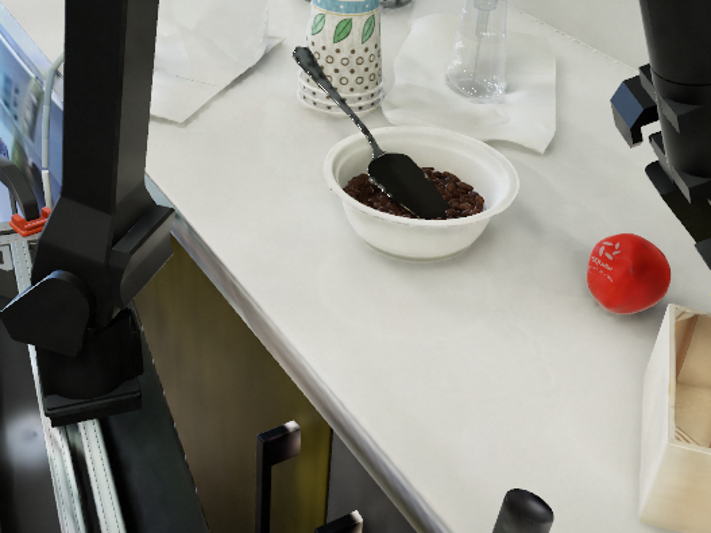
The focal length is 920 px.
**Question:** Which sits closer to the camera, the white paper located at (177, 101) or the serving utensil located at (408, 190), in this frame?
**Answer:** serving utensil

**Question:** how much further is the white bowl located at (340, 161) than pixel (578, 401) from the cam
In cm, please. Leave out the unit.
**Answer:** 14.1

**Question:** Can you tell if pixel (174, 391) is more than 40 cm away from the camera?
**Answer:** Yes.

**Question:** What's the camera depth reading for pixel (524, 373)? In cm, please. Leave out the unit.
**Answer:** 63.0

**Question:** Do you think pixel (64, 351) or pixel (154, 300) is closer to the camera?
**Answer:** pixel (64, 351)

